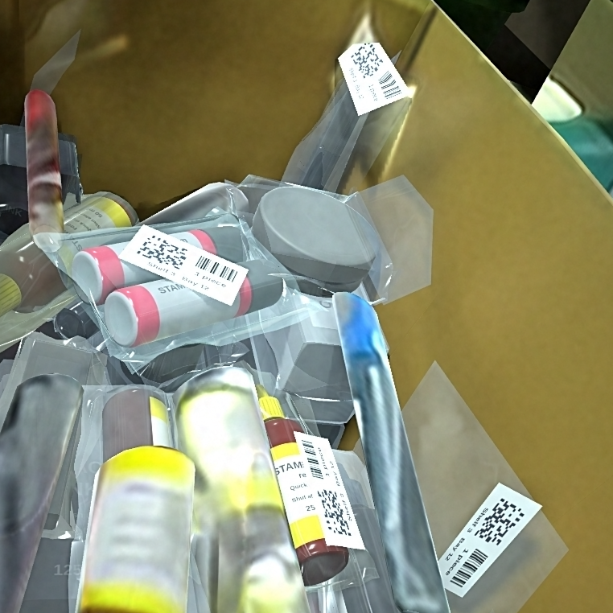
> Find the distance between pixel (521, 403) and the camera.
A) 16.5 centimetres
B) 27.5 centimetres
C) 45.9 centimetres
B)
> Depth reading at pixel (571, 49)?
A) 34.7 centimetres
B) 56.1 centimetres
A)
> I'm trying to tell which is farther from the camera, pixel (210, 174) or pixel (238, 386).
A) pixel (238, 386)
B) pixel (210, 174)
B)
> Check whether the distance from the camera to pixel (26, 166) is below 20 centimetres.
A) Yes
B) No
B)
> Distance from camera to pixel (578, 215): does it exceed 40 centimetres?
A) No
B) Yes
A)
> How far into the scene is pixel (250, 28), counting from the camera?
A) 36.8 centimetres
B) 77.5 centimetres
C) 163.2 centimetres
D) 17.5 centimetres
A)
